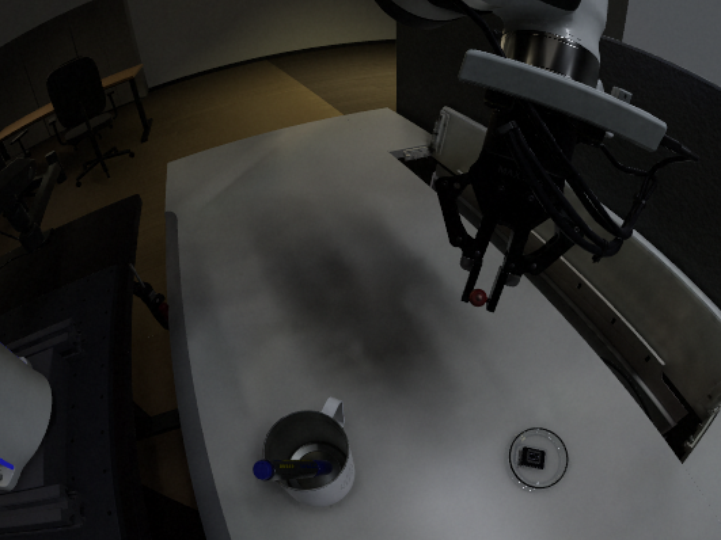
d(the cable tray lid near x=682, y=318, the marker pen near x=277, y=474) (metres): 0.627
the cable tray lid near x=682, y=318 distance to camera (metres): 0.433
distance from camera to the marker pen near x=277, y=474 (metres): 0.271
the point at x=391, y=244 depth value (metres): 0.662
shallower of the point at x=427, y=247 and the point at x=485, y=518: point at x=485, y=518
